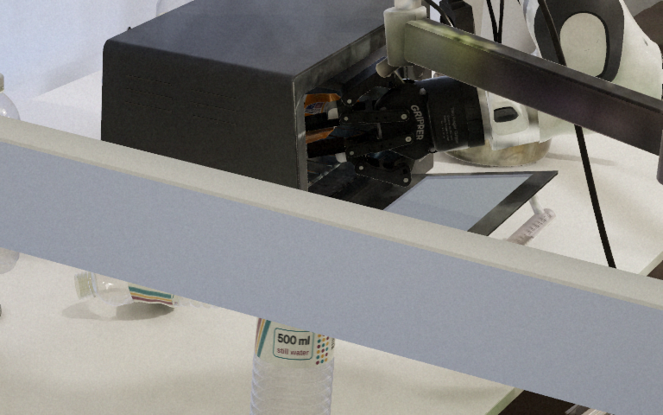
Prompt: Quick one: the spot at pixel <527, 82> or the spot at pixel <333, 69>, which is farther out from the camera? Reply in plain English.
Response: Of the two, the spot at pixel <333, 69> and the spot at pixel <527, 82>, the farther is the spot at pixel <333, 69>.

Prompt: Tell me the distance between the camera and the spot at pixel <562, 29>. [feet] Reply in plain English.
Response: The estimated depth of the spot at pixel <562, 29> from the camera is 6.6 ft.

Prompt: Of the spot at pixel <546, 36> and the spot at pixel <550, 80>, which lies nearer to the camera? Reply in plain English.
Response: Looking at the spot at pixel <546, 36> and the spot at pixel <550, 80>, what sits nearer the lens is the spot at pixel <550, 80>.

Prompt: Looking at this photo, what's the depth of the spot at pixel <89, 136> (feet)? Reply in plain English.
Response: Along the camera's viewing axis, the spot at pixel <89, 136> is 7.9 ft out.

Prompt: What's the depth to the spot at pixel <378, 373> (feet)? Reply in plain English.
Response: The distance from the camera to the spot at pixel <378, 373> is 6.1 ft.

